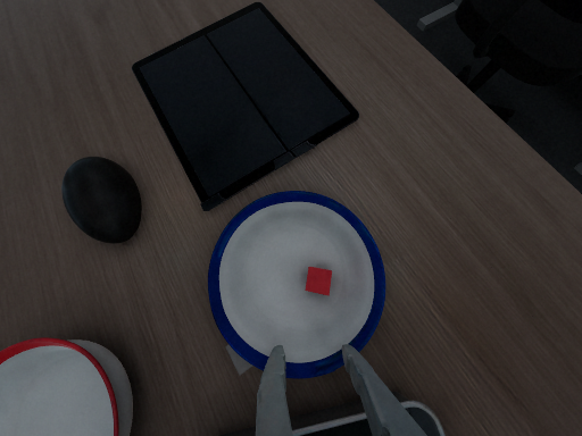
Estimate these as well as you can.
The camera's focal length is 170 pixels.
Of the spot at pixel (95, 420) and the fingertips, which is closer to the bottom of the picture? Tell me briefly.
The spot at pixel (95, 420) is nearer the bottom of the picture than the fingertips.

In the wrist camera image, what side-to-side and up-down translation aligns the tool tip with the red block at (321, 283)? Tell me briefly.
10 millimeters right and 16 millimeters up, roughly.

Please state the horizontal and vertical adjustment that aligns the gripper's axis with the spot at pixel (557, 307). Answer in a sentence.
It's 227 millimeters right and 12 millimeters down.

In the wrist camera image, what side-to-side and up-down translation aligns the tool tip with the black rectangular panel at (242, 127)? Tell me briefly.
74 millimeters left and 163 millimeters up, roughly.

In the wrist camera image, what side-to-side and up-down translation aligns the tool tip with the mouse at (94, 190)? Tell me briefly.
205 millimeters left and 91 millimeters up, roughly.

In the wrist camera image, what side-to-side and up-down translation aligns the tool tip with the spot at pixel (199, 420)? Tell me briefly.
94 millimeters left and 102 millimeters down, roughly.

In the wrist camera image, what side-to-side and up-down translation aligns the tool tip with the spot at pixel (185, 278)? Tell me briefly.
123 millimeters left and 2 millimeters up, roughly.

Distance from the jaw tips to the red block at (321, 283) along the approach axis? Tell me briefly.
Roughly 44 millimeters ahead of the tips.

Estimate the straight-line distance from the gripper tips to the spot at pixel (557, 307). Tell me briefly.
Roughly 233 millimeters.

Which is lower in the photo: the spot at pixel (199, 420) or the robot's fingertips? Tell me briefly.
In the photo, the spot at pixel (199, 420) appears lower than the robot's fingertips.

